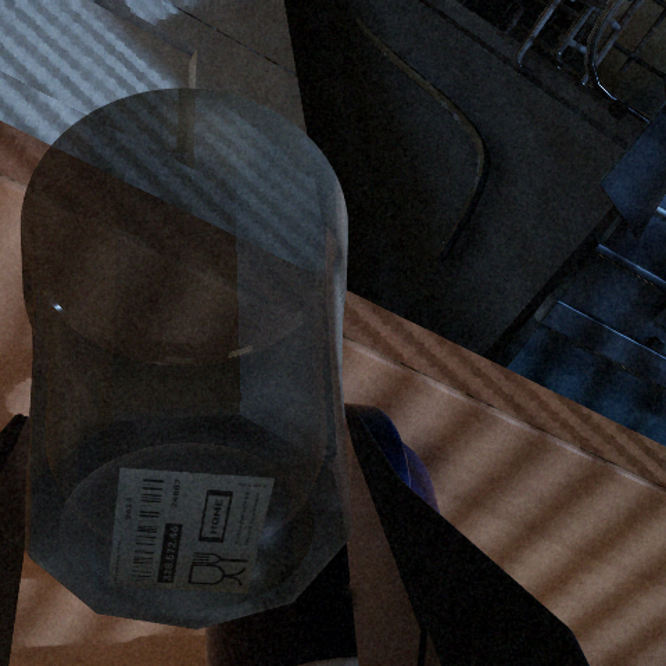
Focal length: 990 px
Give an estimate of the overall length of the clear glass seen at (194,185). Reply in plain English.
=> 120 millimeters end to end.
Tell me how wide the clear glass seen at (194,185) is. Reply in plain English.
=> I'd say 63 millimeters.
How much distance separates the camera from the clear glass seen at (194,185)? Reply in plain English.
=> 212 millimeters from the camera.
